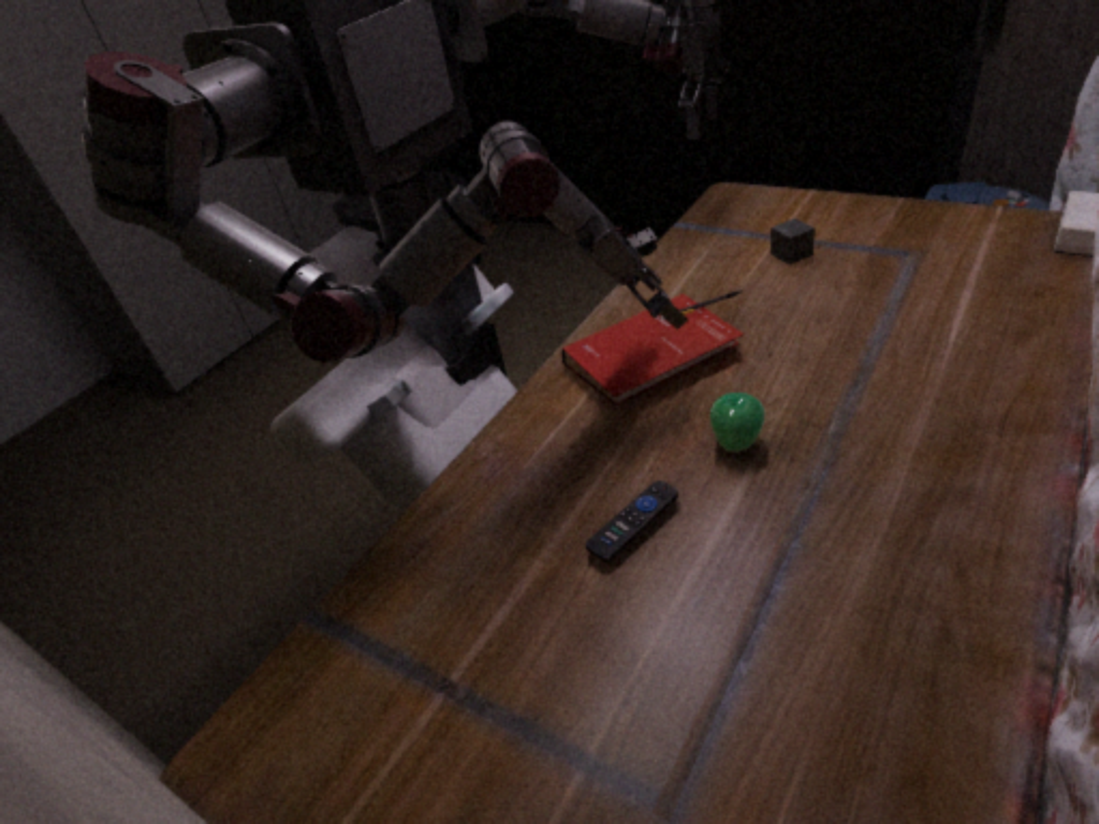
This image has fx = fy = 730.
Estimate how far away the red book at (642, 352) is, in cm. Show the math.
Actual size: about 24.1 cm
Opposite edges: (583, 379), (719, 317)
Size in the image = sqrt((719 - 583)^2 + (379 - 317)^2) = 149 px
Depth = focal length * actual size / size in the image = 730 * 24.1 / 149 = 118.1 cm
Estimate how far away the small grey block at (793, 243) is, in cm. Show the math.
Actual size: about 8.3 cm
Opposite edges: (793, 218), (793, 263)
Size in the image = 263 - 218 = 45 px
Depth = focal length * actual size / size in the image = 730 * 8.3 / 45 = 134.6 cm
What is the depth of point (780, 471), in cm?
93.7
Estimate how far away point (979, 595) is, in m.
0.760
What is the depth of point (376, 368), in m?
1.298
